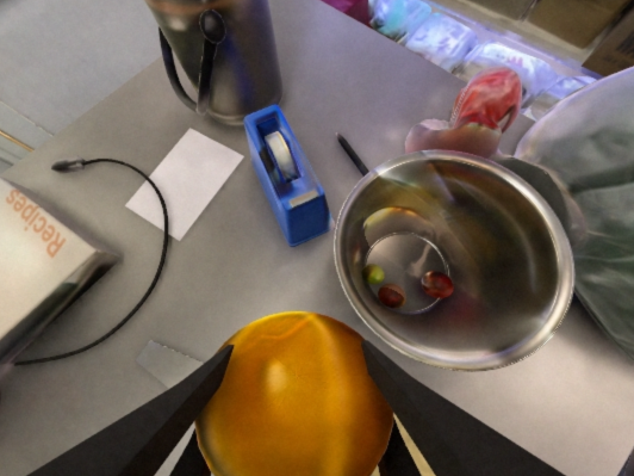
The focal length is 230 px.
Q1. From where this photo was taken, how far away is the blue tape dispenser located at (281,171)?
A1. About 24.6 cm

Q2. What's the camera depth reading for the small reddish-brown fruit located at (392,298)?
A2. About 24.8 cm

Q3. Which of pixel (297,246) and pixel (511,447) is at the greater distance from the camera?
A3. Pixel (297,246)

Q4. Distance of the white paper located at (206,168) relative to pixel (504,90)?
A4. About 36.7 cm

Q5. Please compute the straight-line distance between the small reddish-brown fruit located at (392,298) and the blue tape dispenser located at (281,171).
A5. About 17.8 cm

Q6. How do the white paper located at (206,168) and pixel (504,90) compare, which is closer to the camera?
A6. Pixel (504,90)

